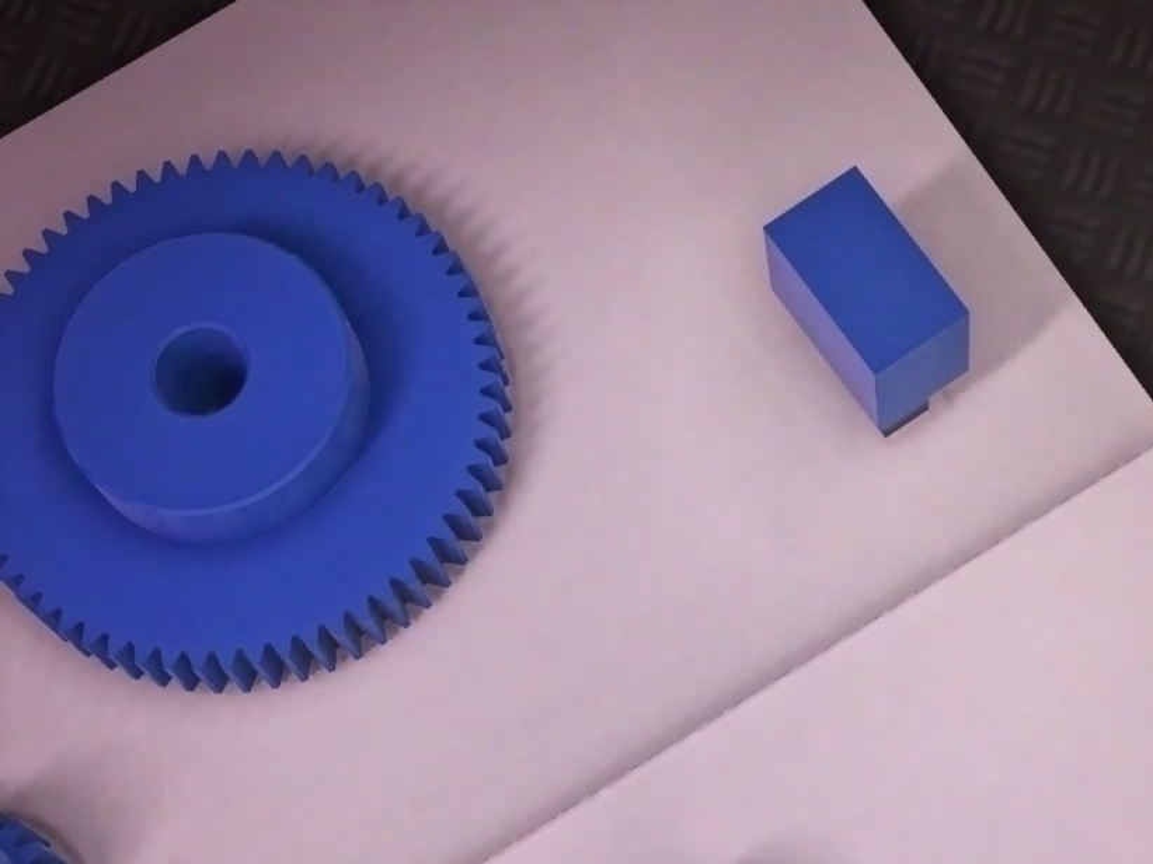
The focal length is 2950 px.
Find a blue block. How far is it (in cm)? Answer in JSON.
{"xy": [838, 237], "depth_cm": 31.3}
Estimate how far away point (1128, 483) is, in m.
0.315
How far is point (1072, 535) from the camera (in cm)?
31.4
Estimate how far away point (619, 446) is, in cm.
33.6
